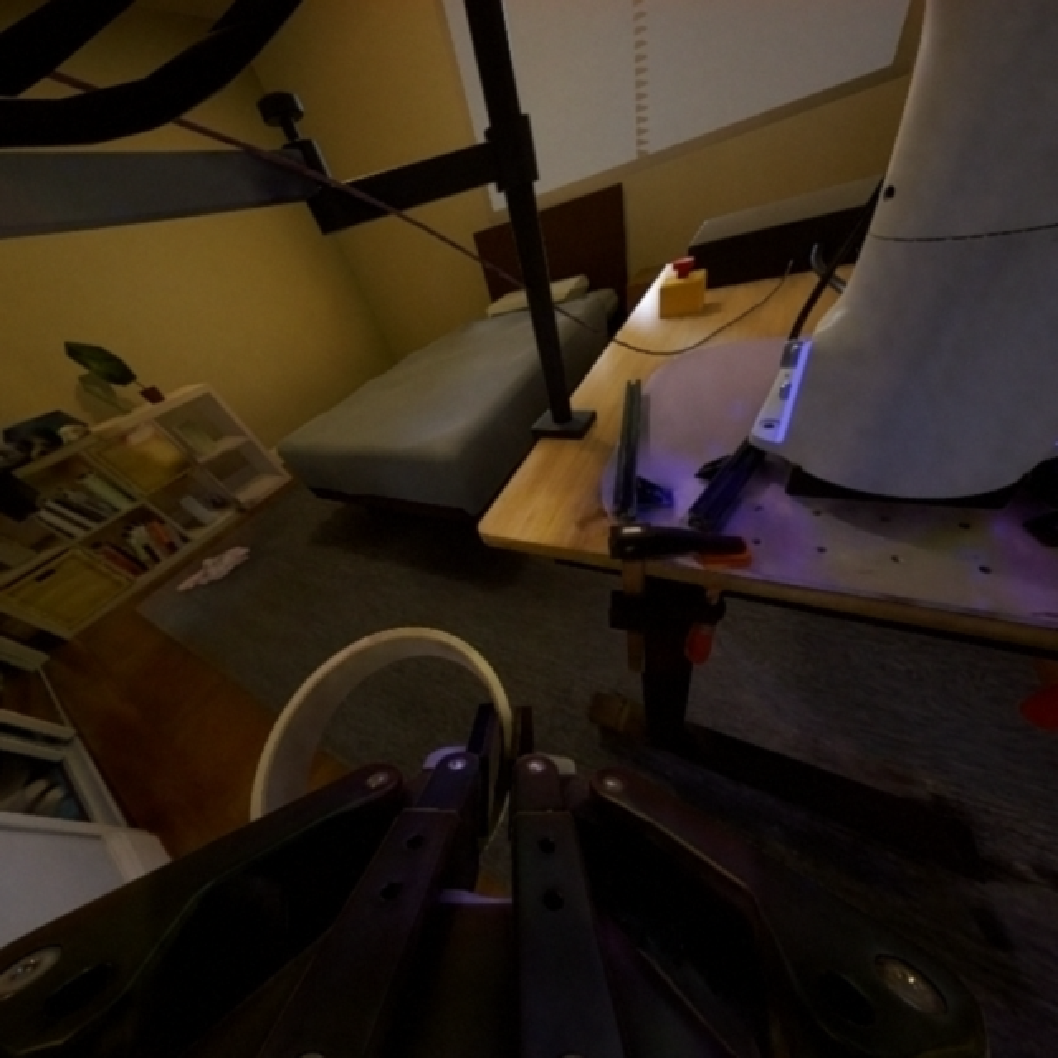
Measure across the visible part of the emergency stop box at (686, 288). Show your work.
Physical span ≈ 8.5 cm
Edge pixels: (660, 288), (705, 288)
Span in the image = 705 - 660 = 45 px
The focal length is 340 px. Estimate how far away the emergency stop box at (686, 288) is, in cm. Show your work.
Distance = focal length · physical span / span in the image = 340 · 8.5 / 45 = 64.2 cm
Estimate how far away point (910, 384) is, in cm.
20.3
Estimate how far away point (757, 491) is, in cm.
30.5
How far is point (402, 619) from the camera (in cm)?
135.1
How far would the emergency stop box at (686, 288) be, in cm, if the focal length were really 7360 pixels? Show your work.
Distance = focal length · physical span / span in the image = 7360 · 8.5 / 45 = 1390.2 cm
